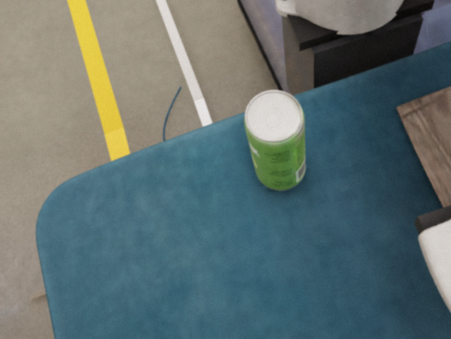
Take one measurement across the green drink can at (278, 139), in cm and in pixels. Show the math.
True size ≈ 5.4 cm
Edge pixels: (248, 141), (304, 139)
Apparent size = √((304 - 248)² + (141 - 139)²) = 56 px
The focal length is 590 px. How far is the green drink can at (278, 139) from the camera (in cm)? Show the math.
Distance from the camera = focal length × true size / apparent size = 590 × 5.4 / 56 = 56.9 cm
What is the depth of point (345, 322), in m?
0.601
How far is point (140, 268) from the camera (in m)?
0.670
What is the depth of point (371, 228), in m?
0.637
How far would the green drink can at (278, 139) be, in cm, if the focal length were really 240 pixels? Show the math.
Distance from the camera = focal length × true size / apparent size = 240 × 5.4 / 56 = 23.1 cm
